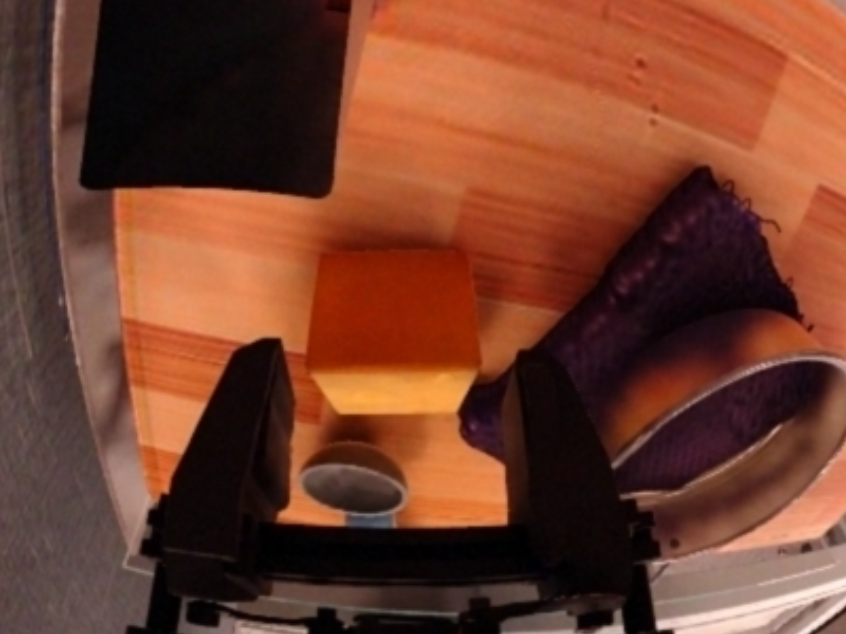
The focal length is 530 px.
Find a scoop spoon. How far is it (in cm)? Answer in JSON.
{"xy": [356, 491], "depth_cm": 17.6}
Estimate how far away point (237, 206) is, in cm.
12.9
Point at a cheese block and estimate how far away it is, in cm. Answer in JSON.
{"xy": [369, 328], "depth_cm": 11.6}
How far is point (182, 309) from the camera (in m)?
0.145
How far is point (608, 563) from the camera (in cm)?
7.7
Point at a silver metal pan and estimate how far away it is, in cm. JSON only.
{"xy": [631, 421], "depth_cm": 12.5}
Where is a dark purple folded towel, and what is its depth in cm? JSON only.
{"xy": [709, 246], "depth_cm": 12.1}
